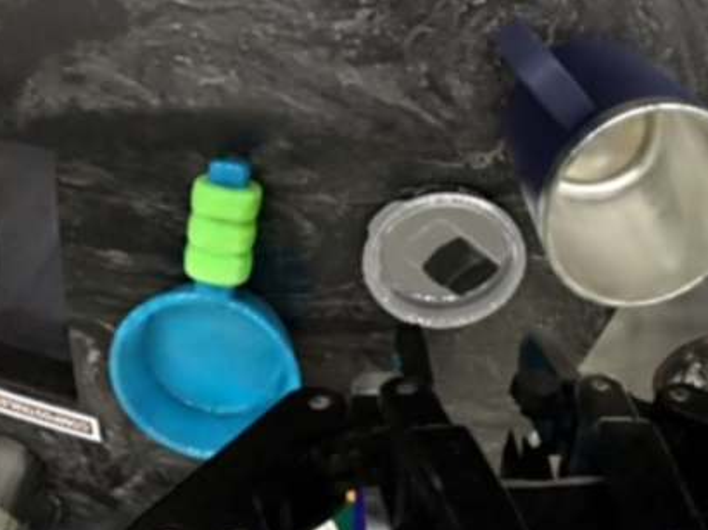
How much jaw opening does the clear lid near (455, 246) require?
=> I'd estimate 0.089m.
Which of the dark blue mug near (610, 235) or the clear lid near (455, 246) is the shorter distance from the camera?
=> The dark blue mug is the nearer one.
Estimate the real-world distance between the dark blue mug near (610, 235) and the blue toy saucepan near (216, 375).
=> It comes to 0.258m.
